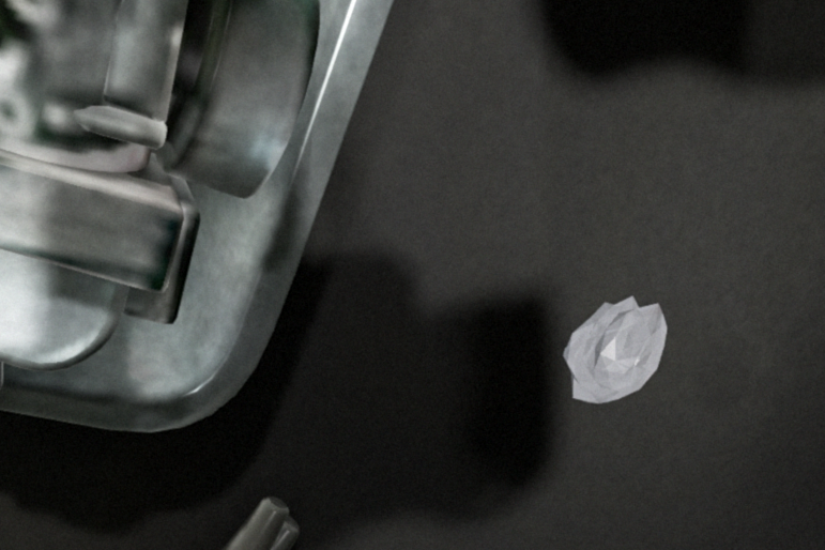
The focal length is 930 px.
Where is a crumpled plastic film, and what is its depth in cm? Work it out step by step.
Location: (613, 346)
Edge pixels: (566, 362), (665, 338)
Span in pixels = sqrt((665 - 566)**2 + (362 - 338)**2) = 102 px
Real span ~ 2.9 cm
Distance from the camera = focal length * real span / span in pixels = 930 * 2.9 / 102 = 26.4 cm
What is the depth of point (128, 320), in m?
0.22
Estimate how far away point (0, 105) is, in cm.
14.9
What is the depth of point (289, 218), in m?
0.20
